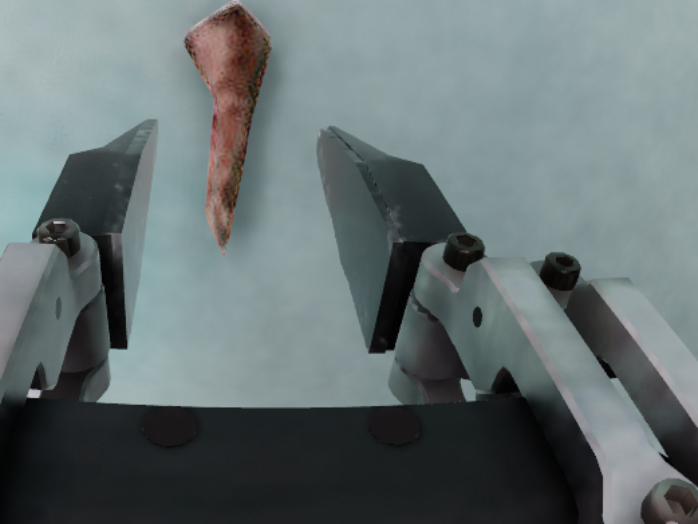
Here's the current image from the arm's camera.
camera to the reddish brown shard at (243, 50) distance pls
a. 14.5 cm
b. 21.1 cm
a

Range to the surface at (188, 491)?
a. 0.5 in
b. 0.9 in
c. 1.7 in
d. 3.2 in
c

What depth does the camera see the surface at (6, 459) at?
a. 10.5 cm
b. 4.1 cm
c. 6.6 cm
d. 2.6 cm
b

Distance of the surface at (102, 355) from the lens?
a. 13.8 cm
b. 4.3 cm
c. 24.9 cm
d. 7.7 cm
d

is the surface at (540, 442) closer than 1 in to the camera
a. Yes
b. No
b

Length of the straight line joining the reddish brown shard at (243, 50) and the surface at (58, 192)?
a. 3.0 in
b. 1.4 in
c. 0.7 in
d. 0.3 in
a

